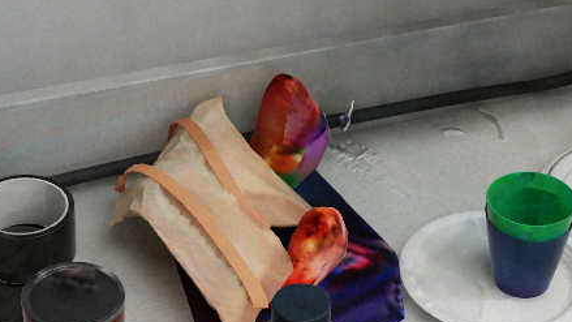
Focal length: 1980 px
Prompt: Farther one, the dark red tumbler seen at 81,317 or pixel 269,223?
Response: pixel 269,223

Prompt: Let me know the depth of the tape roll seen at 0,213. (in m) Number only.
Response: 1.77

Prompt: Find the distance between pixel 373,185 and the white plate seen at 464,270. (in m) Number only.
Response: 0.15

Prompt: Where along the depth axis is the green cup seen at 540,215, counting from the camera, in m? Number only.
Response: 1.81

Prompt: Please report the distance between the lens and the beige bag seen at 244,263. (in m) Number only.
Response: 1.75

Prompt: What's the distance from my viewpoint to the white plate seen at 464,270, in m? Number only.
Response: 1.83

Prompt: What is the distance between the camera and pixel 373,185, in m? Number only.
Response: 1.93

